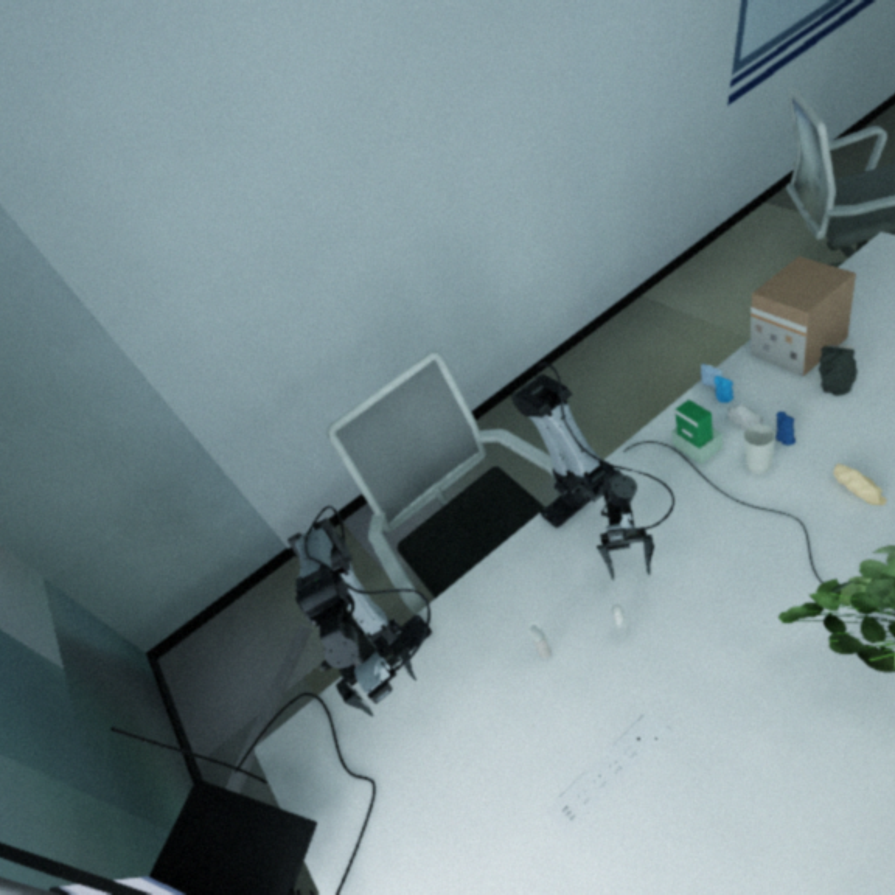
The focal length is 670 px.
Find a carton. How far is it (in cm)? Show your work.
Pixel: (793, 342)
Edge pixels: (784, 369), (815, 261)
Size in the image = sqrt((815 - 784)**2 + (369 - 261)**2) = 112 px
Actual size ~ 30.4 cm
Depth = focal length * actual size / size in the image = 670 * 30.4 / 112 = 181.9 cm
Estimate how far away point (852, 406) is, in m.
1.778
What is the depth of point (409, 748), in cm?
150.9
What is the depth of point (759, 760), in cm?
128.8
